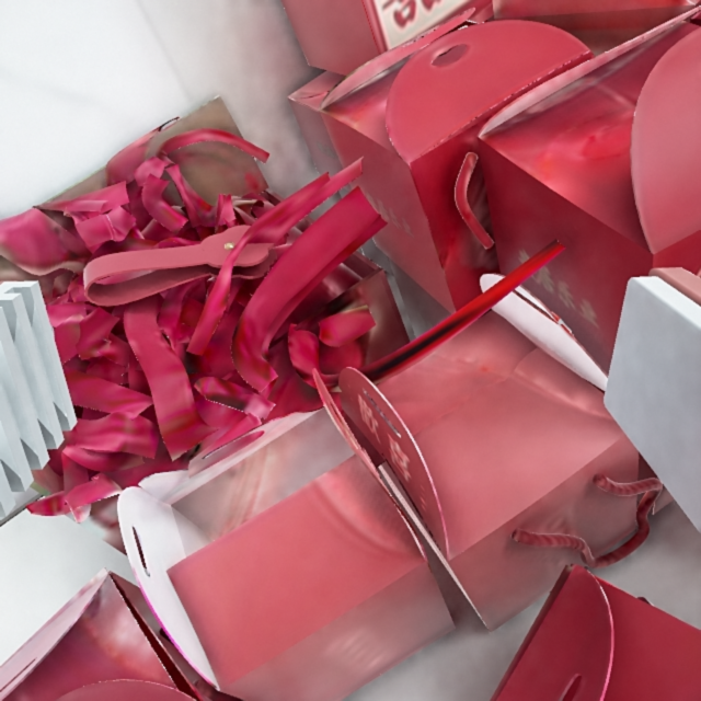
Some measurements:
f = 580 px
Find the real distance, not the image one, between the pink open box at (x=318, y=583) and the spot at (x=310, y=306).
Answer: roughly 14.9 centimetres
Find the real distance, not the image one, between the spot at (x=427, y=296) and the red strap at (x=168, y=272).
Answer: roughly 13.7 centimetres
Find the real distance, not the image one, between the spot at (x=565, y=611) and the spot at (x=593, y=205).
Answer: roughly 12.4 centimetres
Find the real distance, not the image one, between the spot at (x=311, y=308) and the spot at (x=152, y=328).
Answer: roughly 8.2 centimetres
How far from the camera would you say the spot at (x=427, y=296) is?
Answer: roughly 31.8 centimetres
Depth of the spot at (x=593, y=205) from the viewer?
Answer: roughly 17.2 centimetres
Camera-wise, the red strap at (x=168, y=272) or the pink open box at (x=318, y=583), which is closer?
Answer: the pink open box
How much farther away does the spot at (x=310, y=306) sit than the spot at (x=693, y=633)?
Answer: roughly 14.0 centimetres
